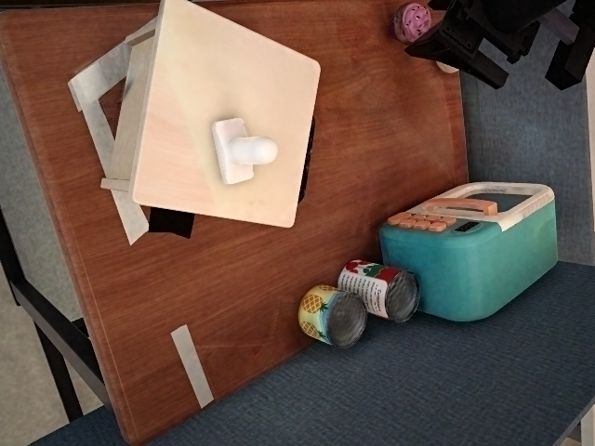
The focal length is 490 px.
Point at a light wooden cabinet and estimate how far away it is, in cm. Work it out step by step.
Location: (195, 72)
Edges: (196, 213), (228, 19)
Size in the image = √((228 − 196)² + (213 − 19)²) = 197 px
Actual size ≈ 14.9 cm
Depth = focal length × actual size ÷ size in the image = 490 × 14.9 ÷ 197 = 37.1 cm
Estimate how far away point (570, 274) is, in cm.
65.7
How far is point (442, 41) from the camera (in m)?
0.524
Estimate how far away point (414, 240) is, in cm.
58.2
